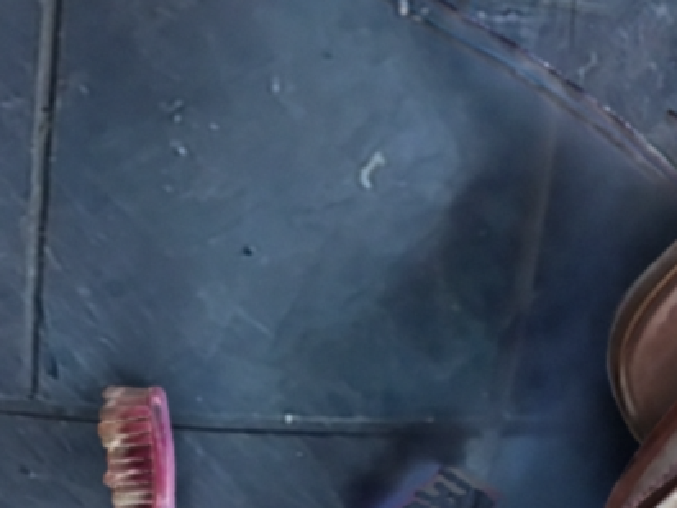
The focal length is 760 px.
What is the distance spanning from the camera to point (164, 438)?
174mm

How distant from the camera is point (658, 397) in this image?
0.187 meters

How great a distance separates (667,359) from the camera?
0.605ft

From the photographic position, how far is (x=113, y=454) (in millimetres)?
173

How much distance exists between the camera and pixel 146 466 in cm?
17.6

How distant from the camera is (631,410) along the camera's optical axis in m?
0.187

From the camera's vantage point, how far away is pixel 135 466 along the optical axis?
0.175m

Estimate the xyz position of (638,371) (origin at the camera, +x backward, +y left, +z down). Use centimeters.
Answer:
(-18.4, -7.8, 3.1)

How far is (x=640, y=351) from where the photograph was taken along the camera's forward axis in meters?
0.182

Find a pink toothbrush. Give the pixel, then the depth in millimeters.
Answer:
[136,459], 175 millimeters
